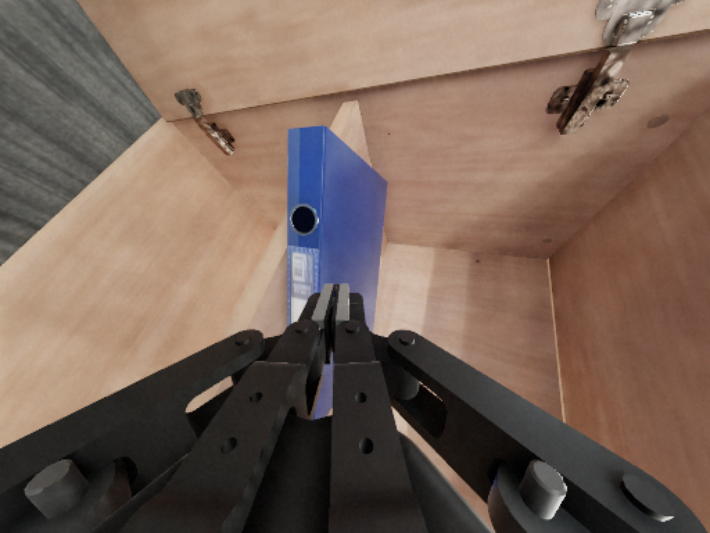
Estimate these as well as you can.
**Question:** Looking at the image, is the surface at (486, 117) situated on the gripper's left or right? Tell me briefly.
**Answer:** The surface at (486, 117) lies to the gripper's right.

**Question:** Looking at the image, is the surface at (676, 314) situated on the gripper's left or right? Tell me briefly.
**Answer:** The surface at (676, 314) lies to the gripper's right.

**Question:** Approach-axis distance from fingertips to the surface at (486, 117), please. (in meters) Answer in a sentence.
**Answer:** The approach-axis offset between the TCP and the surface at (486, 117) is 0.239 m.

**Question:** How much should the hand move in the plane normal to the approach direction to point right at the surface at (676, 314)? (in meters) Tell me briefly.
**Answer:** The gripper should go 0.356 m right and 0.067 m down.

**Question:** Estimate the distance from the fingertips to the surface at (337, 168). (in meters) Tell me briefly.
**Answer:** The surface at (337, 168) lies roughly 0.146 m from the fingertips.

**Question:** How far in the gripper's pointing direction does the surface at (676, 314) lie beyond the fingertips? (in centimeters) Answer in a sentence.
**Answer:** The remaining forward travel before the fingers are even with the surface at (676, 314) is 9.6 cm.

